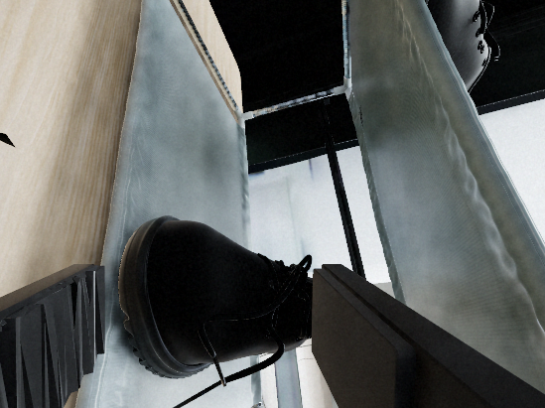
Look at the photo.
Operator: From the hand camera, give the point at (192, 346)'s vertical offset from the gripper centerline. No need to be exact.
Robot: Down: 5 centimetres.
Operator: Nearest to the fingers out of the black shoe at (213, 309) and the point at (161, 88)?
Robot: The black shoe at (213, 309).
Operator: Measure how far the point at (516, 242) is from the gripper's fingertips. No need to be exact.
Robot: About 11 centimetres.
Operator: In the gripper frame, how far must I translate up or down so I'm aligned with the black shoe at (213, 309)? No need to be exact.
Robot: Down: 3 centimetres.
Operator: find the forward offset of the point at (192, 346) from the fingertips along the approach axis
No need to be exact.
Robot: About 6 centimetres.
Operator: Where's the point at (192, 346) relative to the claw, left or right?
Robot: Left.
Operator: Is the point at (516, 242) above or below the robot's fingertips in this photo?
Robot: Above.
